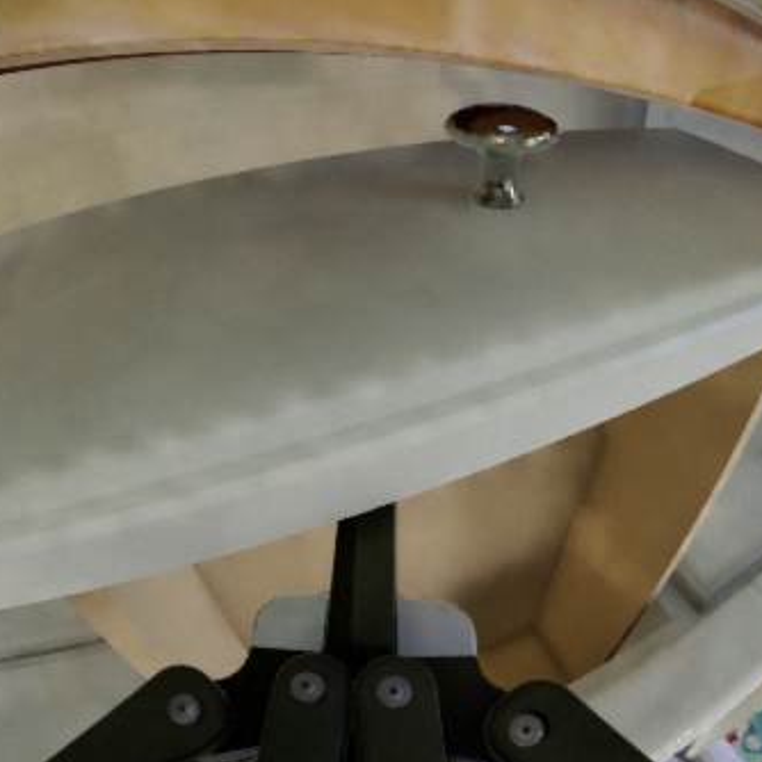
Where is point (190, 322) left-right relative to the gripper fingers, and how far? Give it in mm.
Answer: 36mm to the left or so.
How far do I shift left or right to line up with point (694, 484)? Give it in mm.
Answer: Around 156mm to the right.
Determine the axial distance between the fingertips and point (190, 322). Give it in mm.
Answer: 17mm more.
